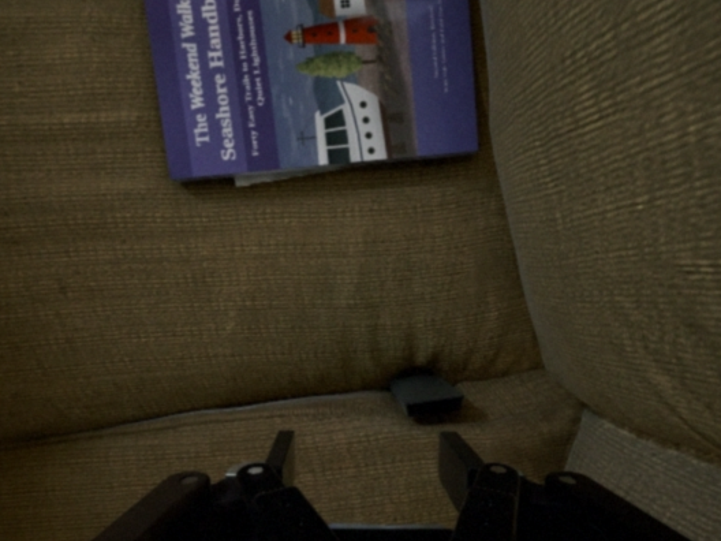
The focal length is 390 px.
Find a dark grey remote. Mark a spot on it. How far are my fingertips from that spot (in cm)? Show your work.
Where the fingertips would meet: at (366, 450), depth ≈ 17.3 cm
Dark grey remote: at (418, 400), depth ≈ 29.7 cm
Ahead = object depth − fingertip depth = 29.7 − 17.3 = 12.4 cm
Right of the fingertips ≈ 4.8 cm
Down from the fingertips ≈ 0.7 cm
Total distance = √(ahead² + right² + down²) = √(12.4² + 4.8² + 0.7²) = 13.3 cm
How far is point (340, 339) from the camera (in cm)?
33.3
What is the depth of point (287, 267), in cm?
31.4
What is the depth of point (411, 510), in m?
0.311
